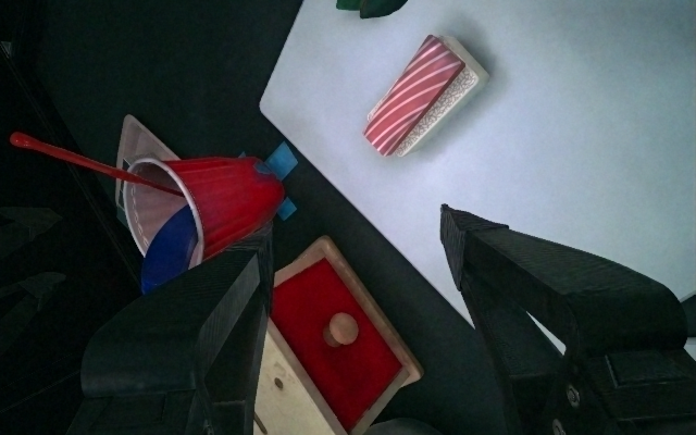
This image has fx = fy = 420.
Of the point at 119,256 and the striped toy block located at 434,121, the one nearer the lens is the striped toy block located at 434,121.
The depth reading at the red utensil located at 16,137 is 24.2 cm.
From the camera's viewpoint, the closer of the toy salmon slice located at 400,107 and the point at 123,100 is the toy salmon slice located at 400,107.
